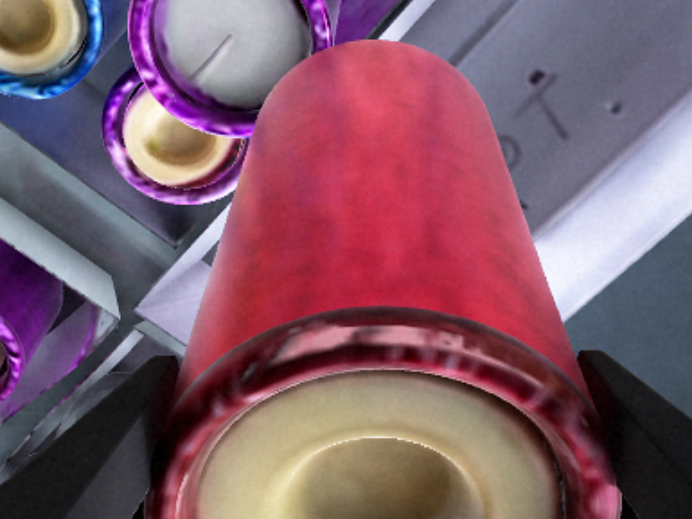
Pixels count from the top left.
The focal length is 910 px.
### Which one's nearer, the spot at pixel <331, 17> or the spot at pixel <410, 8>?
The spot at pixel <331, 17>.

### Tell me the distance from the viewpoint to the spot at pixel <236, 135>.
235 millimetres.

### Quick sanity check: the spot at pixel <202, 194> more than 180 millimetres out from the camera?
Yes.

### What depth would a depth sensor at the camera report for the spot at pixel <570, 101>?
341 millimetres.

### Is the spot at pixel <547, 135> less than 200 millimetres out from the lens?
No.

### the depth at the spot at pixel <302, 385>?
94 millimetres.

